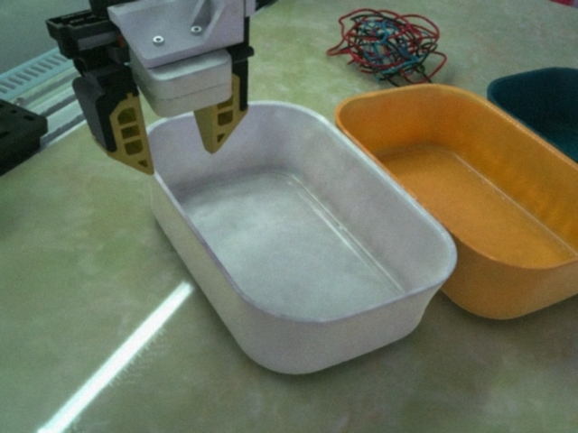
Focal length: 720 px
camera to the white box located at x=325, y=291 distance pls
~53.3 cm
please estimate depth for the red cable located at x=416, y=15
~85.3 cm
Pixel x=456, y=28 is it farther from camera than pixel x=377, y=262?
Yes
